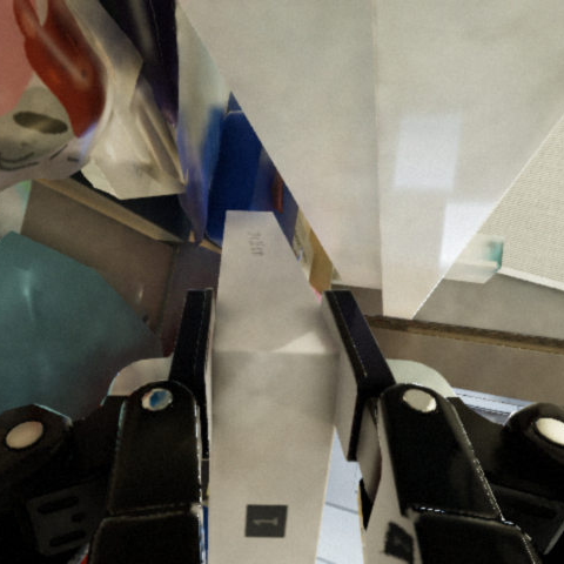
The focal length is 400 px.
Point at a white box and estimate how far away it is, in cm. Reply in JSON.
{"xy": [269, 429], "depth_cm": 9.2}
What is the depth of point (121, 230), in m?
0.229
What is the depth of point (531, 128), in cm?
9.1
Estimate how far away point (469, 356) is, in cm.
55.7
